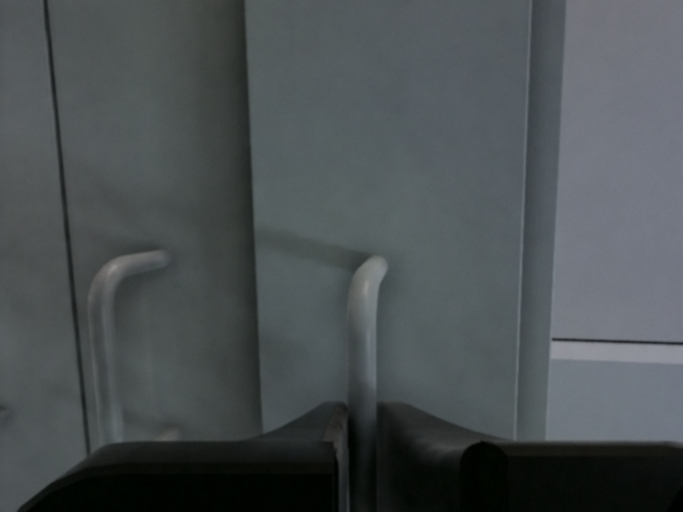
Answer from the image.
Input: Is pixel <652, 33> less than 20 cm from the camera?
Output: no
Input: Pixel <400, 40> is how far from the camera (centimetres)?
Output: approx. 10.0 cm
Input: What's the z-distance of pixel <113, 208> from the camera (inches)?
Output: approx. 5.4 in
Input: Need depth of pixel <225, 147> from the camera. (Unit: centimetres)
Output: approx. 12.7 cm
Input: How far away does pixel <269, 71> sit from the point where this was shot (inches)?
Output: approx. 4.2 in
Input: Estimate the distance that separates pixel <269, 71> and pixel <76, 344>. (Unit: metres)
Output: approx. 0.121 m
